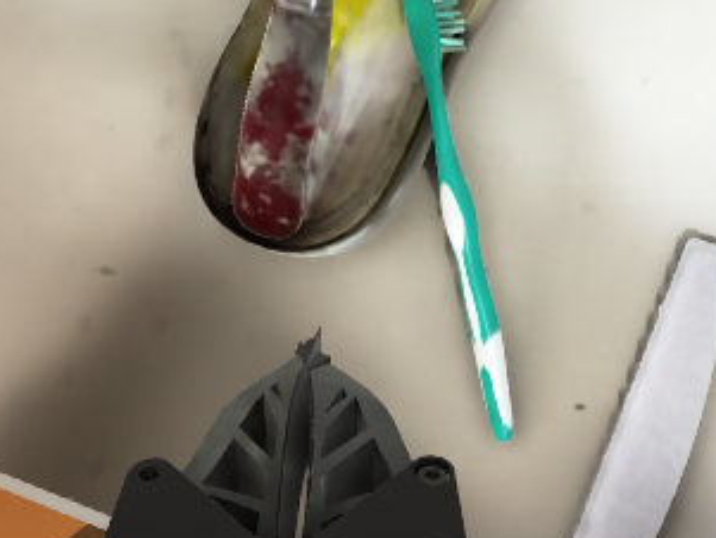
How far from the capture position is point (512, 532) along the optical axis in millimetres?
328

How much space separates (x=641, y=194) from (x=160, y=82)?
20.3 centimetres

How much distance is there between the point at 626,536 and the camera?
0.32 meters

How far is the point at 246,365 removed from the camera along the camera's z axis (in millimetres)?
340

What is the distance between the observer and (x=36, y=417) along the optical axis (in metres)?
0.35

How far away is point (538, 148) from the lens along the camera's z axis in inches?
12.77

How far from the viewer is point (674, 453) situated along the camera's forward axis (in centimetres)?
31.6

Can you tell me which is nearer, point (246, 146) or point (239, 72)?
point (246, 146)

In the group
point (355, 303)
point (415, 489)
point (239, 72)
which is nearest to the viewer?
point (415, 489)

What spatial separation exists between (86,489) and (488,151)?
0.722ft

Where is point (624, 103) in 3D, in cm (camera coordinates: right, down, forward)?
(10.6, -6.6, 32.0)

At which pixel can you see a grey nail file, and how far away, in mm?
[688, 305], 314 mm

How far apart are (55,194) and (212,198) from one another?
0.09 meters

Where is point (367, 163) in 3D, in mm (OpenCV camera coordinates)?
(4, -40, 305)

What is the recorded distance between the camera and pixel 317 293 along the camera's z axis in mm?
336

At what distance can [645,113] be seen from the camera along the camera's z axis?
1.048 feet

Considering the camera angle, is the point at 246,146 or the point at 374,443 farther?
the point at 246,146

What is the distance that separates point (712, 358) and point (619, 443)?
0.160ft
